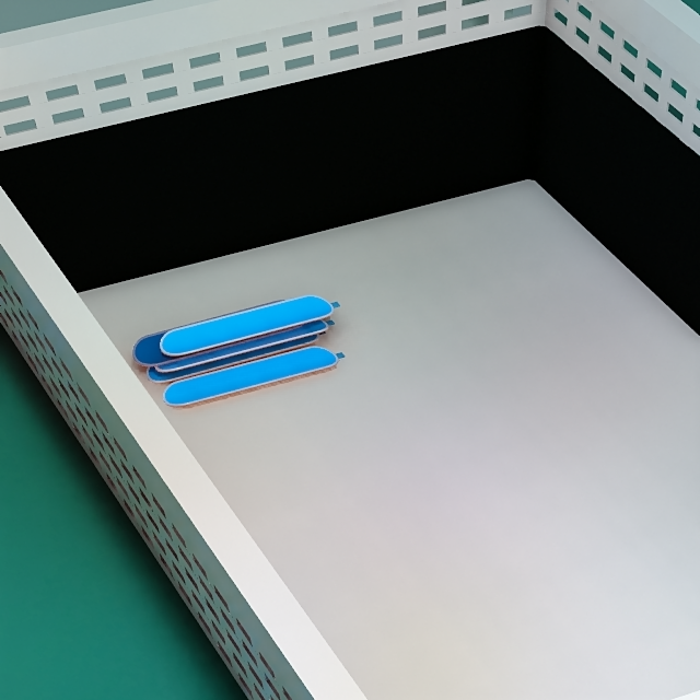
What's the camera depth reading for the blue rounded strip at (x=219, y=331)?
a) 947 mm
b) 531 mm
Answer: a)
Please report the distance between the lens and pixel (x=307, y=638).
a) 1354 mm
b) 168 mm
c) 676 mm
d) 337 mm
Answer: c)
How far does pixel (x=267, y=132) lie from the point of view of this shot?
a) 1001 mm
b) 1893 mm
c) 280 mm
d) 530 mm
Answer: a)
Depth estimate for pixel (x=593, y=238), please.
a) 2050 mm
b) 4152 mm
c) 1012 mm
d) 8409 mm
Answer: c)
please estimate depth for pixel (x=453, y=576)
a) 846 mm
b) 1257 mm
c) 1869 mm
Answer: a)
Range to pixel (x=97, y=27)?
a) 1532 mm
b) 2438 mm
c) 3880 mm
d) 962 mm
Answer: d)
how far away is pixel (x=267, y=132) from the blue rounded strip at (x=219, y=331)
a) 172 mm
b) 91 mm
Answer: b)
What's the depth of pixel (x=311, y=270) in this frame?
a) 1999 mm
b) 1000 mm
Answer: b)
